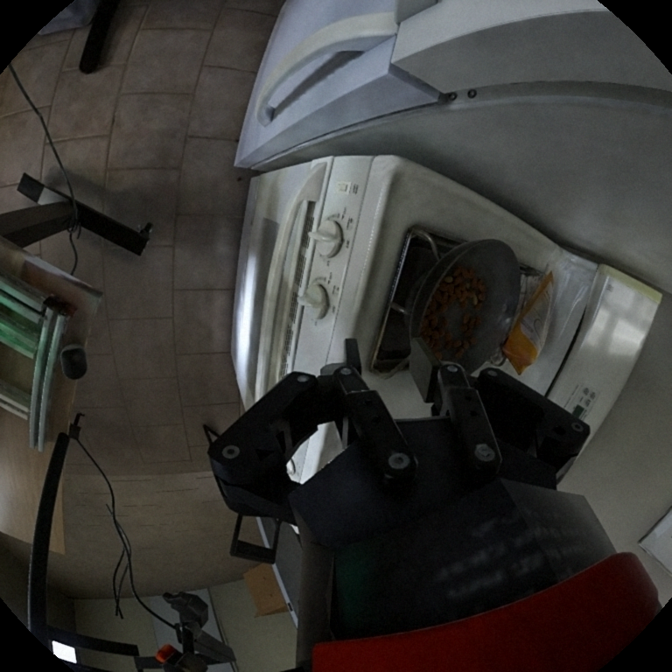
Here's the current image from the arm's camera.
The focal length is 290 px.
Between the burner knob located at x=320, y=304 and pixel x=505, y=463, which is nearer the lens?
pixel x=505, y=463
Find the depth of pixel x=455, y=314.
approx. 39.1 cm
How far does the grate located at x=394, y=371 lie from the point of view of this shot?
approx. 39.6 cm
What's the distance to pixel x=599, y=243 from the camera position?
approx. 37.7 cm
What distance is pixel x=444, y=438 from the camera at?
approx. 8.7 cm
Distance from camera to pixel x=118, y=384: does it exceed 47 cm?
yes
